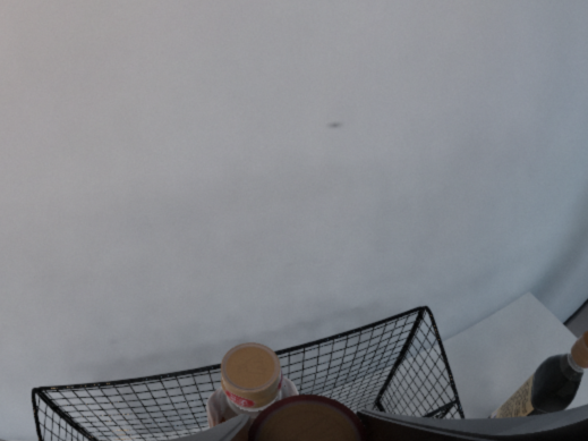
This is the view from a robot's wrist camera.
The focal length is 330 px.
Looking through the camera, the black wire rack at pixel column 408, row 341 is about 310 mm away.
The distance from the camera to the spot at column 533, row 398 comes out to 262 mm.
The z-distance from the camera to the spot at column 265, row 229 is 245 mm.
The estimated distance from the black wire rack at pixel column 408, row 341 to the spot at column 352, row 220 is 148 mm.
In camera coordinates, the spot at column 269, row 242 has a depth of 252 mm.
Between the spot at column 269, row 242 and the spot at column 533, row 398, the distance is 343 mm.
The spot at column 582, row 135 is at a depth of 376 mm.
